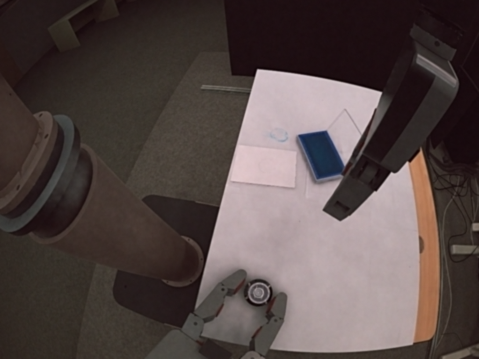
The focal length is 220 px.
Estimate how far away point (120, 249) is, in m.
0.301
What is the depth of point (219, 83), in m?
1.612
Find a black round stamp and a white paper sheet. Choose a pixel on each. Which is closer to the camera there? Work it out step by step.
Black round stamp: at (257, 289), depth ≈ 32.2 cm
White paper sheet: at (255, 170), depth ≈ 51.2 cm
Compare the depths: 32.2 < 51.2
Answer: black round stamp
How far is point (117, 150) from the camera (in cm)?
135.2
